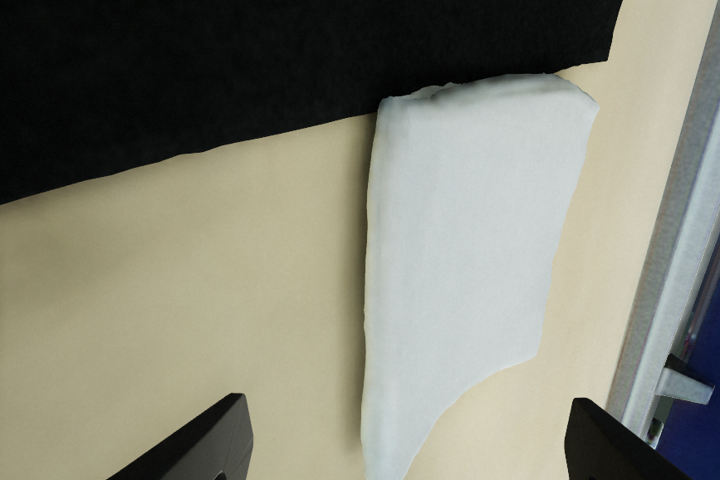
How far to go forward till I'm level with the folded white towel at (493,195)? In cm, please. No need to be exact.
13
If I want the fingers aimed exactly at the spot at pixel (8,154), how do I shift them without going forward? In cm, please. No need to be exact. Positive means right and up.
(-7, +5)
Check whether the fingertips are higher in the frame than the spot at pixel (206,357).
no
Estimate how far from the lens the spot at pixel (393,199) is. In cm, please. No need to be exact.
16
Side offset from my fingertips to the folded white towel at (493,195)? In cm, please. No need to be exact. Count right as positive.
+3
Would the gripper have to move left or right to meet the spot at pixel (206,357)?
left
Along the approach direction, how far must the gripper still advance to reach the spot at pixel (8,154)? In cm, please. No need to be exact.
1
